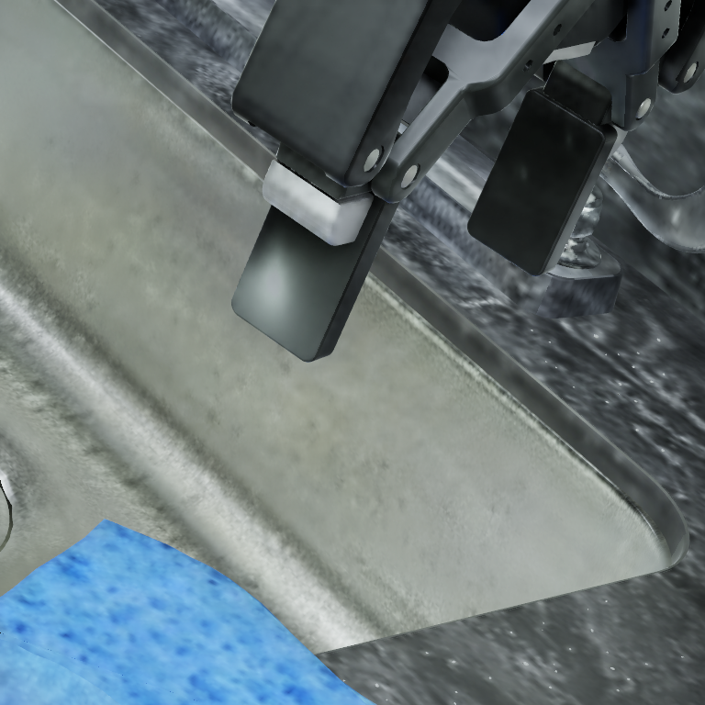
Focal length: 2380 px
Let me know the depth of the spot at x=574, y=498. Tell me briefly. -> 32.2in.
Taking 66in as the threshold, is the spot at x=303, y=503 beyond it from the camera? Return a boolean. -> False
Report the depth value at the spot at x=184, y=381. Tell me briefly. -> 37.2in.
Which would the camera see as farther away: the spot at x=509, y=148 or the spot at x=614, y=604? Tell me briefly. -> My answer is the spot at x=614, y=604.
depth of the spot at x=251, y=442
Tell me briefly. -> It's 36.2in away.
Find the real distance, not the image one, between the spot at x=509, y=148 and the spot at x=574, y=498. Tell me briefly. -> approx 12.0in
